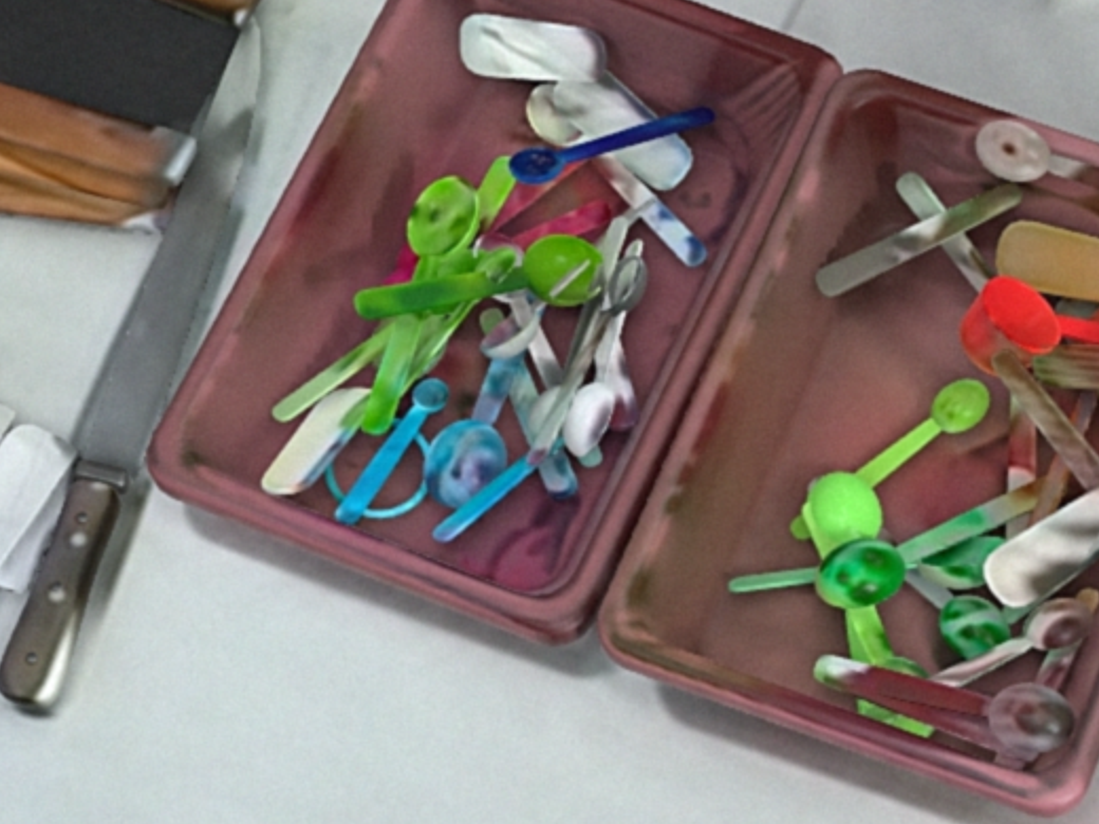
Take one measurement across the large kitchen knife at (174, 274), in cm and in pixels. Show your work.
Actual size ≈ 37.1 cm
Opposite edges: (20, 705), (259, 40)
Size in pixels = √((259 − 20)² + (705 − 40)²) = 707 px
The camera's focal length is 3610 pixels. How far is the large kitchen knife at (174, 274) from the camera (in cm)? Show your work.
Depth = focal length × actual size / size in pixels = 3610 × 37.1 / 707 = 189.4 cm
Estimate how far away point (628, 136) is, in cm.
179.1
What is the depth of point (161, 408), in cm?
178.3
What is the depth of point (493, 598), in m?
1.670
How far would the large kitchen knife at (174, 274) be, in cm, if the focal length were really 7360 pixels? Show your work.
Depth = focal length × actual size / size in pixels = 7360 × 37.1 / 707 = 386.2 cm
